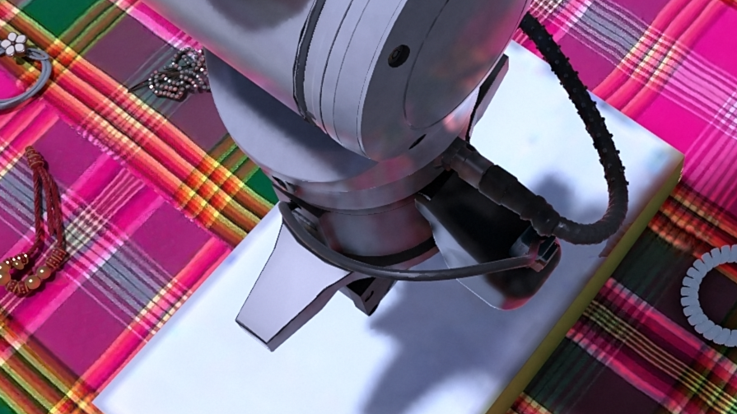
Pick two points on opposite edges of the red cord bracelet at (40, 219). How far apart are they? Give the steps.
Actual size: about 6.7 cm
Edge pixels: (23, 292), (50, 177)
Size in the image = sqrt((50 - 23)^2 + (292 - 177)^2) = 118 px
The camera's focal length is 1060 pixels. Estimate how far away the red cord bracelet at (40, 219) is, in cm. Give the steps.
Distance = focal length * actual size / size in the image = 1060 * 6.7 / 118 = 60.2 cm
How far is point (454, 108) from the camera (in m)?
0.275
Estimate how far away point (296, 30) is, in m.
0.230
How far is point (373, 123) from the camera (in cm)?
24.0
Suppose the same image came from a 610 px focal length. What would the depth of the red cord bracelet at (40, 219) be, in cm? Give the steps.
Distance = focal length * actual size / size in the image = 610 * 6.7 / 118 = 34.6 cm
